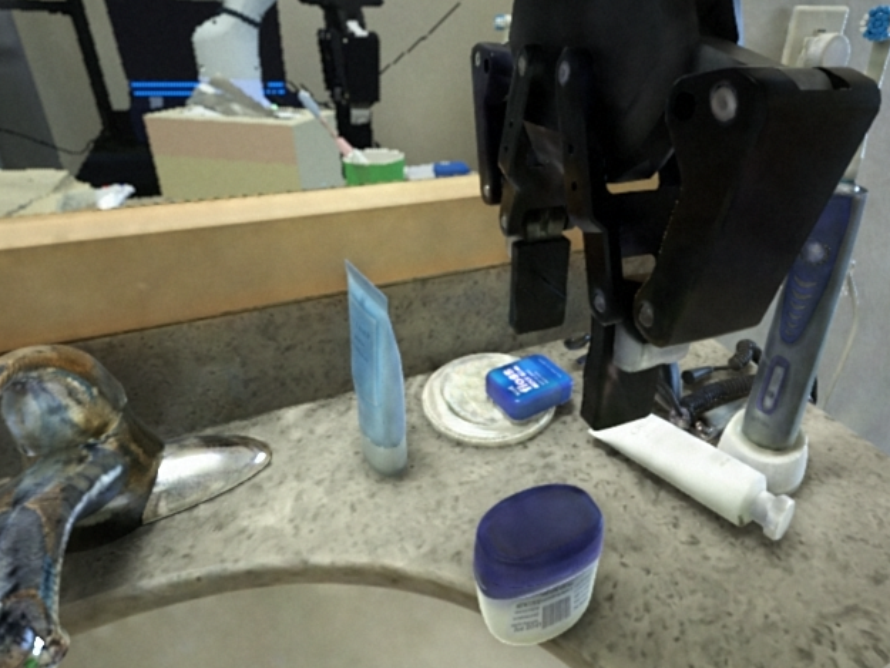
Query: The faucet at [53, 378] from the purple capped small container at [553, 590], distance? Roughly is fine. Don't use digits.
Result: Nine inches.
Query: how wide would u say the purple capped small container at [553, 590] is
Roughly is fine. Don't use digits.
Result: Two inches.
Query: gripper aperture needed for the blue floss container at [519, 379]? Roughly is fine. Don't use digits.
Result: Two inches.
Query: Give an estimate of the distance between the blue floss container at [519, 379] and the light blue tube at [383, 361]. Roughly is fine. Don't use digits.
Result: Four inches.
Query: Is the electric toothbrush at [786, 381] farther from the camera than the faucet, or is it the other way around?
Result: The electric toothbrush.
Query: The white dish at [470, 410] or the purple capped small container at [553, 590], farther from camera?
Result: The white dish.
